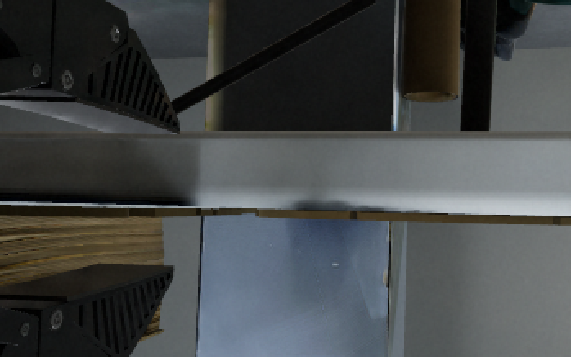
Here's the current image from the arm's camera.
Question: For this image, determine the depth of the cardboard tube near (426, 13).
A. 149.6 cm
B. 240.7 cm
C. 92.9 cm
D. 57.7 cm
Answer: C. 92.9 cm

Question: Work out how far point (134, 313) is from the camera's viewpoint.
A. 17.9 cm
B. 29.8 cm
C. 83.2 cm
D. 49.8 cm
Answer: A. 17.9 cm

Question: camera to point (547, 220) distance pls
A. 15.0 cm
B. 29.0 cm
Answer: B. 29.0 cm

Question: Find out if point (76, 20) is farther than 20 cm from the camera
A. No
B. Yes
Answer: A. No

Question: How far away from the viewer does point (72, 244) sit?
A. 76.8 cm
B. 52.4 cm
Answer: A. 76.8 cm

